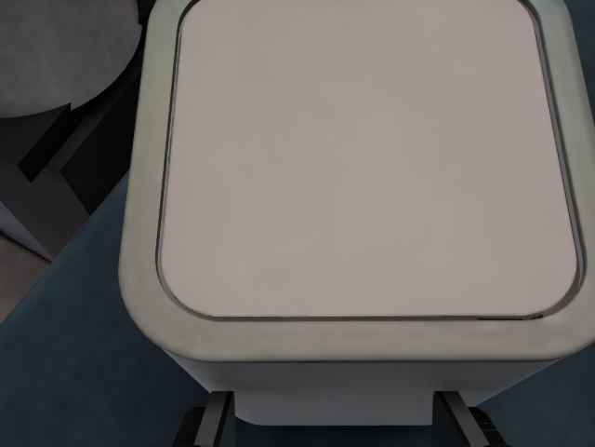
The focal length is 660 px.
**What's the distance between the spot at pixel (277, 60) and the spot at pixel (502, 212)? Give it in cm.**
About 8.3 cm

**how far between the spot at pixel (471, 440) and the spot at pixel (403, 38)
Give it in cm.**
About 12.2 cm

**i need the depth for the spot at pixel (277, 60)
Give it in cm.**
About 20.8 cm

